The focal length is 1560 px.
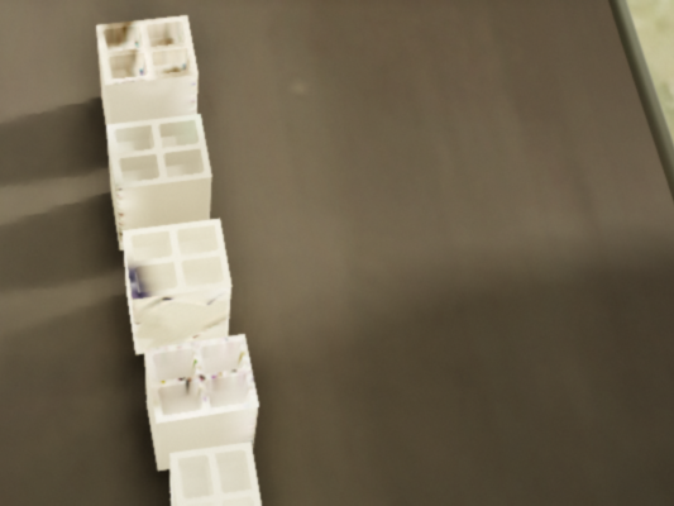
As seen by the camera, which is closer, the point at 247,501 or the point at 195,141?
the point at 247,501

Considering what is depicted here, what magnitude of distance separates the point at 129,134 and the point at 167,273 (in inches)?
1.13

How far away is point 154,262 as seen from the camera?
27.2 centimetres

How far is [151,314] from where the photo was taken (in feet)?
0.904

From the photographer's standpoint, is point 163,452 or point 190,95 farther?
point 190,95

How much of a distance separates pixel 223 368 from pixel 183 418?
0.013m

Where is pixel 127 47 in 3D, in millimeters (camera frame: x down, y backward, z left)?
(-39, -297, 40)

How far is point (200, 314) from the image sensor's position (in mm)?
279

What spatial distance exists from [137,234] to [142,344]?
23 millimetres

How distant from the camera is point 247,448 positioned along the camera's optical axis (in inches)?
10.17

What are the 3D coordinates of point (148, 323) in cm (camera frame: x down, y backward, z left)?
(1.3, -27.9, 3.4)

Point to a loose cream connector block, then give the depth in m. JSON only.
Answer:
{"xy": [181, 311], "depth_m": 0.277}

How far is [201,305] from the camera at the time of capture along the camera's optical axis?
27.6 centimetres

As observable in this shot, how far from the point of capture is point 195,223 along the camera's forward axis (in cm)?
27.7

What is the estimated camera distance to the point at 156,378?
263 millimetres

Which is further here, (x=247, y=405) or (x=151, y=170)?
(x=151, y=170)

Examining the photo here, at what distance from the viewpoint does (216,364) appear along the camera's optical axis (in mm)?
269

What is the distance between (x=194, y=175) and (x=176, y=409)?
4.4cm
